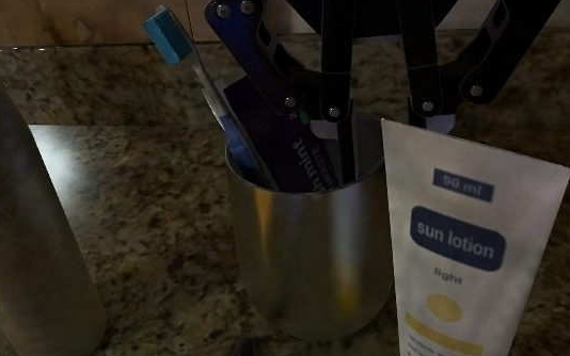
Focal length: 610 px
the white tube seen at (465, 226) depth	207mm
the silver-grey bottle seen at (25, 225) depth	276mm
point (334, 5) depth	226mm
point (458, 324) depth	228mm
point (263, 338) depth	342mm
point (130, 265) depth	395mm
